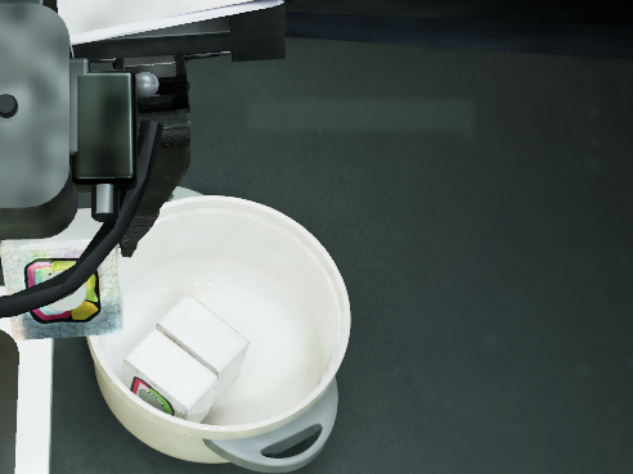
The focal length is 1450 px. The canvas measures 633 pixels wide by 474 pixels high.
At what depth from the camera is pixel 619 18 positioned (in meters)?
0.831

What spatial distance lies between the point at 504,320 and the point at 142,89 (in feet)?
1.394

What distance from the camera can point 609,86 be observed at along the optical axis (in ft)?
2.631

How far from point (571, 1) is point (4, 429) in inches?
16.37

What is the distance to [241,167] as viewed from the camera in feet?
2.424

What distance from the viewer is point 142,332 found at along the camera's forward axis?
0.679m

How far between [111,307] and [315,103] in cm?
31.2

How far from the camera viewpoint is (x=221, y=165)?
738mm

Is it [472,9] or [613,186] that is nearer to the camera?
[613,186]

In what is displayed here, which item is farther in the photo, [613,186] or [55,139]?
[613,186]

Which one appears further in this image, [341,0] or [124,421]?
[341,0]

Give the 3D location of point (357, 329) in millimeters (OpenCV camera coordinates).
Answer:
(20, 45, 701)

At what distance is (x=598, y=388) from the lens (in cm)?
70.5

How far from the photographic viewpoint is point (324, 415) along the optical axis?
2.039 feet

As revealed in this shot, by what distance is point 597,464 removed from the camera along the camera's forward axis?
684mm

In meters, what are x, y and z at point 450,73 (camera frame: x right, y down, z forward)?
(0.072, -0.088, 0.790)

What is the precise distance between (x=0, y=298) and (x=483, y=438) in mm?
408
